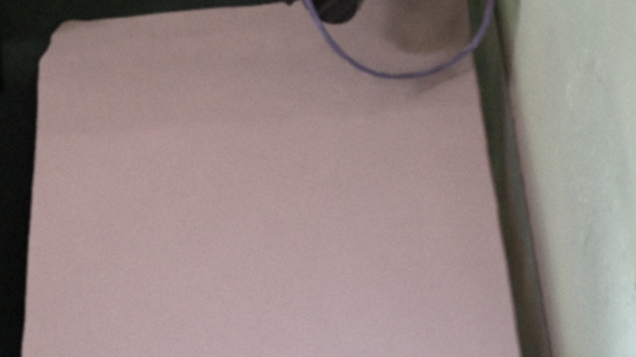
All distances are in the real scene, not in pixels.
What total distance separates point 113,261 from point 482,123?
1.204 ft

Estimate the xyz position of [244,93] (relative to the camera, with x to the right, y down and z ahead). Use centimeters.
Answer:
(-7.1, -8.3, 144.8)

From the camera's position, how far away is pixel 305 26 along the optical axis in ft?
4.933

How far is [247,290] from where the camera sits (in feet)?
4.297

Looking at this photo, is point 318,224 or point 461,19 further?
point 461,19

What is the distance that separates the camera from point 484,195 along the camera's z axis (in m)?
1.359

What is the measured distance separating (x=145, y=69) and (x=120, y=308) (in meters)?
0.281

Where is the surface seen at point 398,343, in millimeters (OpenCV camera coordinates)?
(67, 138, 1270)

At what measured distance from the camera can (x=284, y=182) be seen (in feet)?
4.523

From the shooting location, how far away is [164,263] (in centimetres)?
133.0

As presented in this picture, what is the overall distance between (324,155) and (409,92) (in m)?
0.111

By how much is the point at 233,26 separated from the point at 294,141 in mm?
170

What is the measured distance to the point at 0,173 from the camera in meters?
1.410

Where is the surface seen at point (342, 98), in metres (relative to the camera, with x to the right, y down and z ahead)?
(0.024, -0.077, 1.436)

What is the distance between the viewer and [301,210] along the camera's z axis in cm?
135.9

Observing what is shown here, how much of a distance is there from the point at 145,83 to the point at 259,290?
0.274 m

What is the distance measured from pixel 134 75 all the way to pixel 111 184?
13.8 centimetres

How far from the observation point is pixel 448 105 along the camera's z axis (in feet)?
4.672

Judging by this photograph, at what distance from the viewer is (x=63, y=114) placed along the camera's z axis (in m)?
1.443
